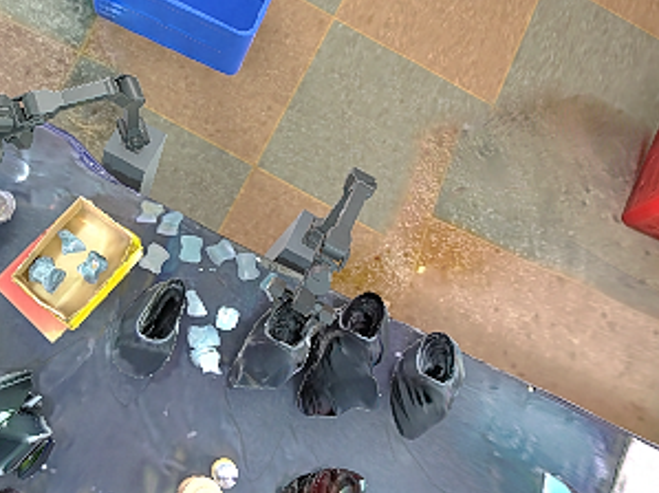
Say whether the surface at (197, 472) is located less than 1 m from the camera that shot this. no
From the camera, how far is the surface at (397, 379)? 2.48 m
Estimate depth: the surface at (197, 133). 3.36 m
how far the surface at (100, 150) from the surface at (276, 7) 1.01 m
